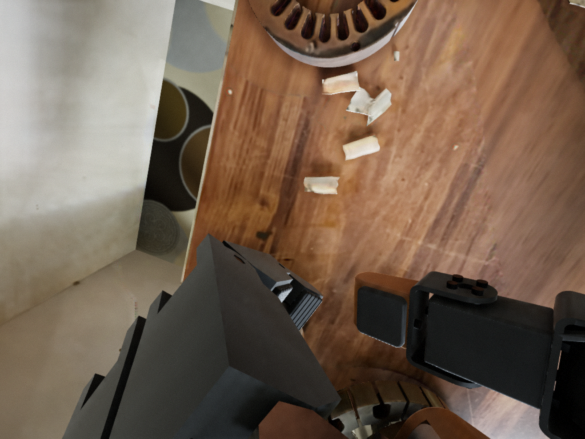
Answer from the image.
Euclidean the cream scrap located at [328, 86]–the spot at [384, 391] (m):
0.199
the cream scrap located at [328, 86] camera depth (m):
0.168
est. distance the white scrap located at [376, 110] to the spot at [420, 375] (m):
0.192
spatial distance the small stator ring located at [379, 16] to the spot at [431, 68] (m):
0.040
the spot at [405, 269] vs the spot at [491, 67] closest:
spot at [491, 67]
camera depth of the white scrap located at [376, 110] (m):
0.165
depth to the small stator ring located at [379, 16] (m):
0.148
